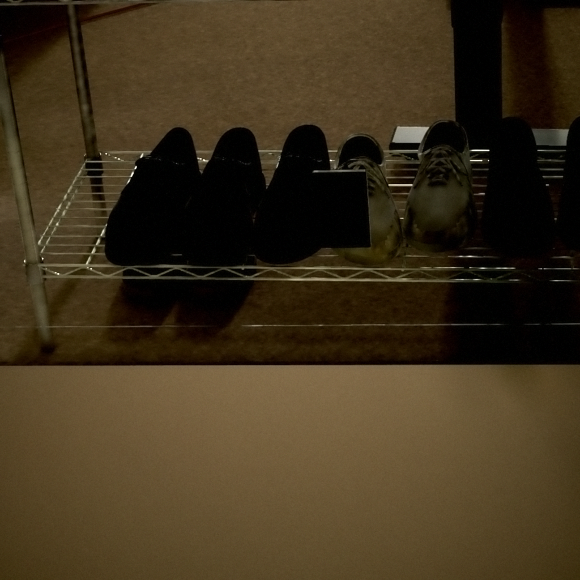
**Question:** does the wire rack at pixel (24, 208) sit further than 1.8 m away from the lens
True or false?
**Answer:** True.

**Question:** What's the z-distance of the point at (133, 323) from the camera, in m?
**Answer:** 2.67 m.

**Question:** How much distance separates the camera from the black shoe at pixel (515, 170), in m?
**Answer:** 2.49 m.

